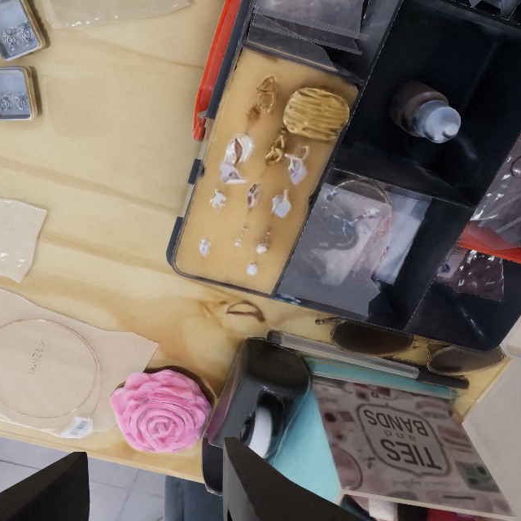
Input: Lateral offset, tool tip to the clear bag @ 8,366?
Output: Left: 115 mm
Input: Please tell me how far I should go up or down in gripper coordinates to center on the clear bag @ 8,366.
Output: Down: 79 mm
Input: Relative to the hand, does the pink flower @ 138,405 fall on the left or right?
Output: Left
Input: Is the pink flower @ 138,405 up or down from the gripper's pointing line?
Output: Down
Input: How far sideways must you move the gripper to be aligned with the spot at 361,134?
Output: Right: 93 mm
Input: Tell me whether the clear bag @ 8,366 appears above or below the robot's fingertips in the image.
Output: Above
